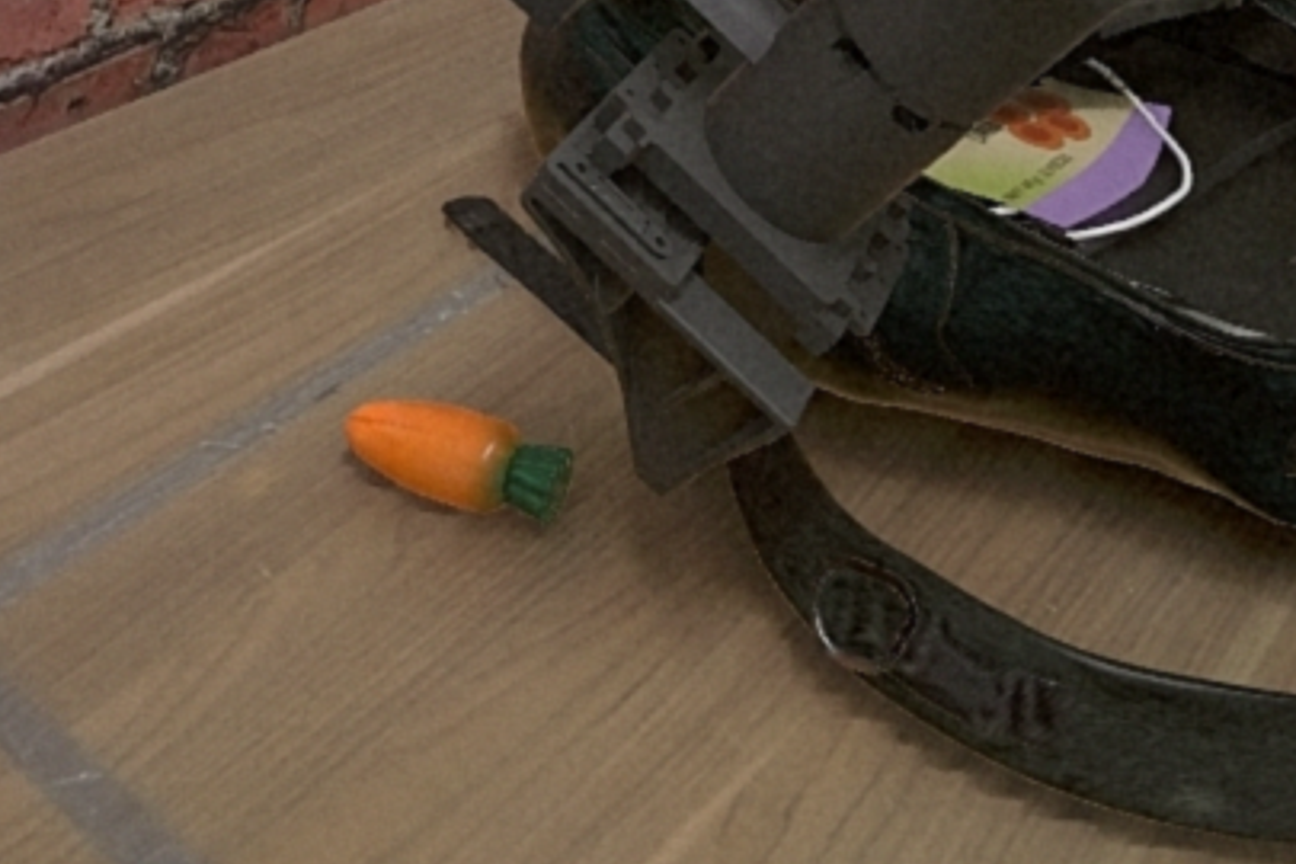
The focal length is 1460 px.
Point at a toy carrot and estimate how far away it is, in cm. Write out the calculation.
Pixel: (427, 449)
Endpoints: (345, 423), (569, 490)
Size in the image = √((569 − 345)² + (490 − 423)²) = 234 px
Physical size ≈ 9.1 cm
Depth = focal length × physical size / size in the image = 1460 × 9.1 / 234 = 56.8 cm
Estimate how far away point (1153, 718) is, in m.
0.436
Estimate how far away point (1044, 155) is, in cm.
65.6
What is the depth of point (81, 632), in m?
0.509
